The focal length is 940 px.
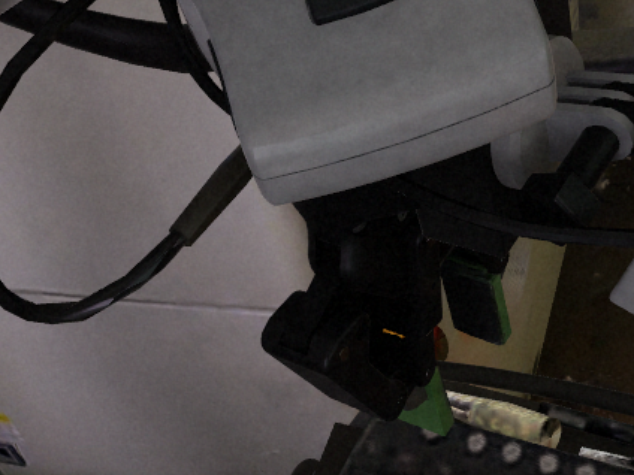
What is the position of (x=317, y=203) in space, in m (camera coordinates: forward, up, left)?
(0.277, 0.010, 0.000)

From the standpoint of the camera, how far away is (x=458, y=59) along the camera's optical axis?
7.40 inches

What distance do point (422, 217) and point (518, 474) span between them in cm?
18.4

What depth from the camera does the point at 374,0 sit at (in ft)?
0.65

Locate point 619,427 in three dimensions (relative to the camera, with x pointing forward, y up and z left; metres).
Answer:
(0.434, -0.086, -0.136)

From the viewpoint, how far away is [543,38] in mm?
188

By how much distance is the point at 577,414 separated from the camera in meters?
0.45

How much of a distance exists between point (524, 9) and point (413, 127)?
0.03 meters

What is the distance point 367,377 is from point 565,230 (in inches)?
4.19

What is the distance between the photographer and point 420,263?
30.3cm

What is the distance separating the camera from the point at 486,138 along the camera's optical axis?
19.5 centimetres

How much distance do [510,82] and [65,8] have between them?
0.14 metres

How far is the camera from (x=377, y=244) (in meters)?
0.29

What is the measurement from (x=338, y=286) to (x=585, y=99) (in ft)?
0.30

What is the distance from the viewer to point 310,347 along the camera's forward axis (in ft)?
0.93

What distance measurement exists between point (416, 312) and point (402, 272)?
16mm

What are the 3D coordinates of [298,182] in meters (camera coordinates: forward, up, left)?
(0.196, 0.011, 0.004)

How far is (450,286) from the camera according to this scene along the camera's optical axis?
38.0 cm
